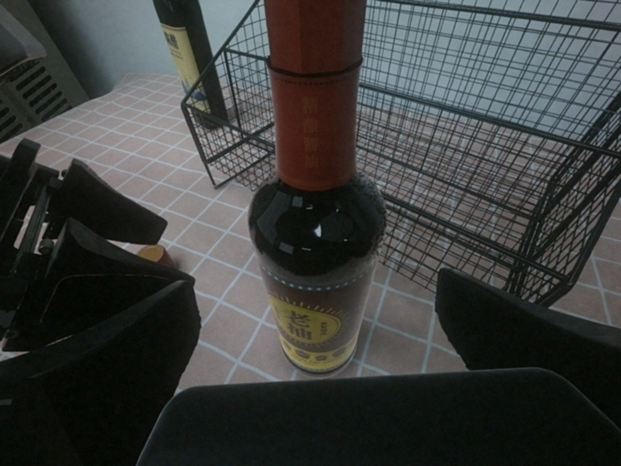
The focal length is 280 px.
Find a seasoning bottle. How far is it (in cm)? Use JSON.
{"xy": [324, 227], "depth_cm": 9.8}
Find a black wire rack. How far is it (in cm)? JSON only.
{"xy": [600, 185], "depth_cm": 16.4}
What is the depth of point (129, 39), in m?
0.628
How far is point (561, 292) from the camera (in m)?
0.146
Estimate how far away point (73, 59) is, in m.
0.744
